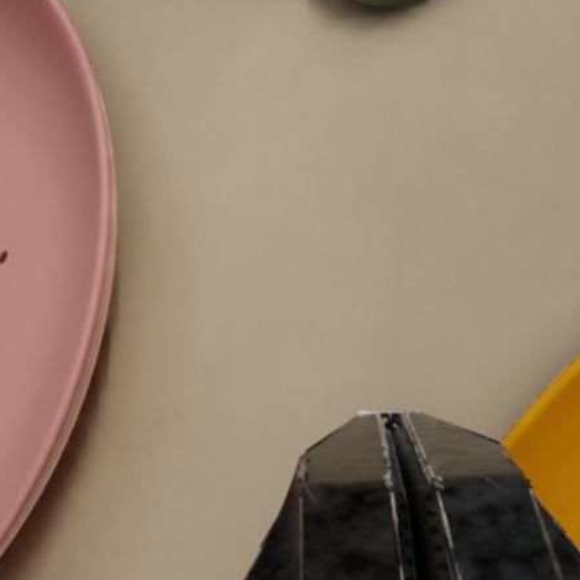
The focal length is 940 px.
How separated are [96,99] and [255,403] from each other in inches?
2.62

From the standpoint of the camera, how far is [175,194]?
203mm

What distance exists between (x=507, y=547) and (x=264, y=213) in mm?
133

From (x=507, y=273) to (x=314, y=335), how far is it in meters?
0.038

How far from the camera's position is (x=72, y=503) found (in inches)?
7.49

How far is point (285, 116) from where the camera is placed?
197 mm

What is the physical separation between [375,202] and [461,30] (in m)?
0.038

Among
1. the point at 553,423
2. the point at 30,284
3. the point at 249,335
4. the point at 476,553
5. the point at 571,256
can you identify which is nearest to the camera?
the point at 476,553

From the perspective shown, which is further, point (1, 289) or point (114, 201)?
point (1, 289)

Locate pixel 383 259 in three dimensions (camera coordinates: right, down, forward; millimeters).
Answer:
(18, -6, 177)

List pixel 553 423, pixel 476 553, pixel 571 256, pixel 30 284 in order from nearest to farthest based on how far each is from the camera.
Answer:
pixel 476 553 → pixel 553 423 → pixel 571 256 → pixel 30 284

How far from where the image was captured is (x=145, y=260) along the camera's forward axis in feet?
0.659

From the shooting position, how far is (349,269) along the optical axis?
18.0 cm

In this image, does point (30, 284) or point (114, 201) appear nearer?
point (114, 201)

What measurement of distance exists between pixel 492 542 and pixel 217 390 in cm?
12.2

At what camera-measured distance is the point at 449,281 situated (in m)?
0.170

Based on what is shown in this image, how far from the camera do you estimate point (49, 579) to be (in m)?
0.187

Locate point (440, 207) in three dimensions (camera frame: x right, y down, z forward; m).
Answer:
(0.028, -0.015, 0.176)

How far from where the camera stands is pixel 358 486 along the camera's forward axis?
7.2cm

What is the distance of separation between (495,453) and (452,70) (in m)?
0.119

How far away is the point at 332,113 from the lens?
7.55 inches

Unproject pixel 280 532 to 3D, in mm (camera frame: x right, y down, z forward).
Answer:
(-1, 20, 78)

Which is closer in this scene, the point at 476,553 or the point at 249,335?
the point at 476,553
